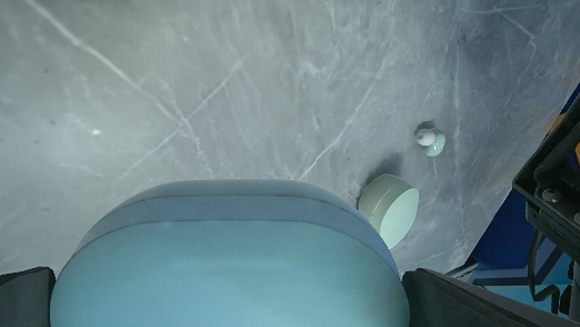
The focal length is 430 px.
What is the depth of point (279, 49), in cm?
18.9
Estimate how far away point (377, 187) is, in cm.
29.2
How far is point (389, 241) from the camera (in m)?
0.304
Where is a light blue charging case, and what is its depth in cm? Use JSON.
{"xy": [292, 248], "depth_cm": 6.4}
